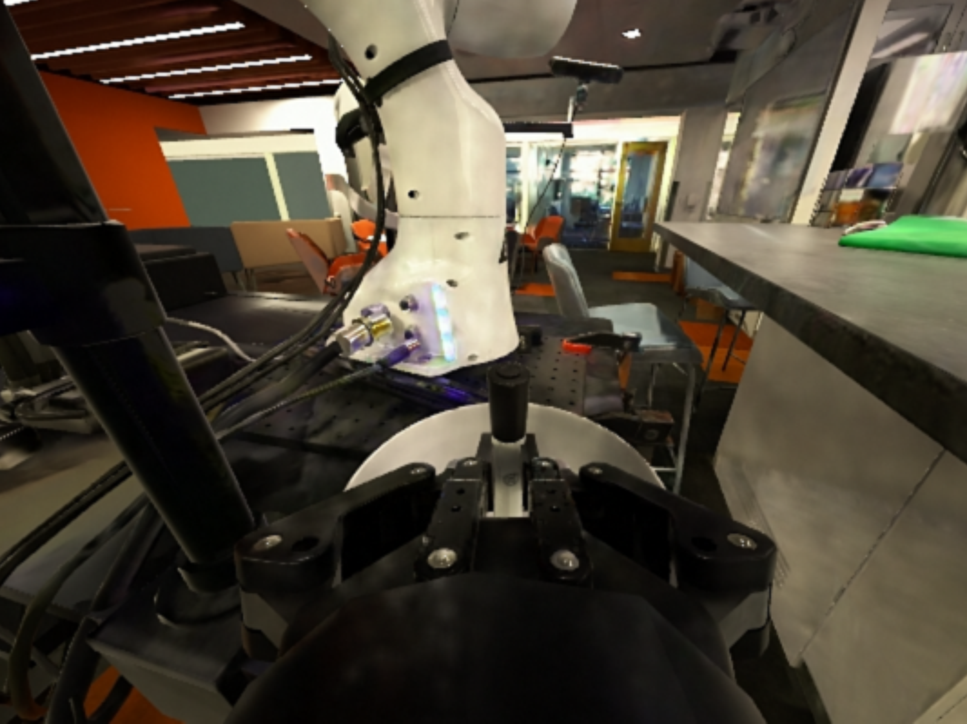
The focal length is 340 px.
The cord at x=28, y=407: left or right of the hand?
left
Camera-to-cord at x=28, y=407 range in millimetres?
~269 millimeters
